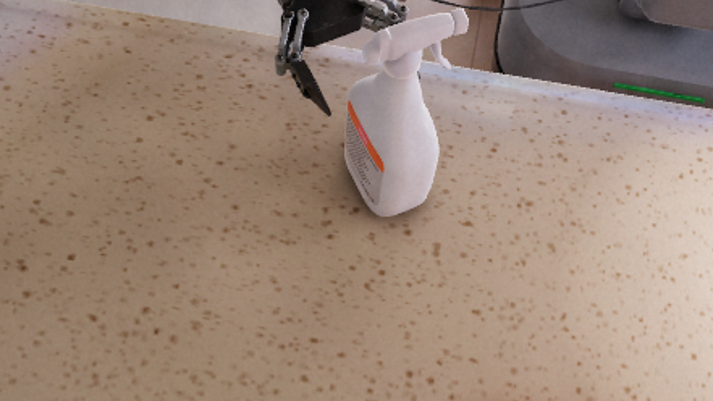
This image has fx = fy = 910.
Let me know the depth of the white spray bottle at (387, 130).
=> Looks like 78.5 cm.
Tell me: the spot at (227, 97) or the spot at (393, 151), which is nearer the camera?
=> The spot at (393, 151) is nearer the lens.
Determine whether the spot at (235, 12) is positioned at a distance of less than 500 cm from the camera.
=> yes
Depth of the spot at (159, 181) from the viewer?
=> I'd say 90.8 cm.
Can you tell how far the spot at (236, 65) is from the camera?
=> Maybe 97.5 cm.
What's the camera's distance to the spot at (408, 274)?
=> That's 87.1 cm.
What's the depth to the spot at (372, 172)?
=> The depth is 83.7 cm.
Could you work out the distance between the white spray bottle at (387, 130) and the spot at (408, 274)?
=> Just about 15.8 cm.
